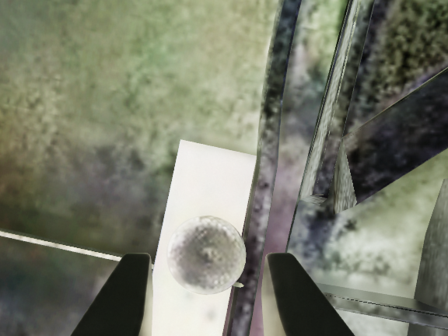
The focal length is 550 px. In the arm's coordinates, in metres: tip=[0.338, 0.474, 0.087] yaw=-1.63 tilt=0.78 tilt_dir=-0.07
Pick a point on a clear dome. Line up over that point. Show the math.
Clear dome: at (218, 256)
Going straight down, the gripper lands at: (204, 268)
Offset right in the picture ≈ 0.002 m
Offset up in the picture ≈ 0.002 m
Picture right, in the arm's axes = (cos(yaw), sin(yaw)) = (cos(-1.63), sin(-1.63)) = (-0.059, -0.998)
Picture up, in the arm's axes = (-sin(yaw), cos(yaw)) = (0.998, -0.059)
Move = offset right × picture right + offset up × picture up = 0.002 × (-0.059, -0.998) + 0.002 × (0.998, -0.059) = (0.002, -0.002) m
Goal = tip + move = (0.338, 0.474) + (0.002, -0.002) = (0.340, 0.472) m
Distance to move = √(0.002² + (-0.002)²) = 0.003 m
Lined up before the move (within 0.02 m)? 0.003 < 0.02, so yes
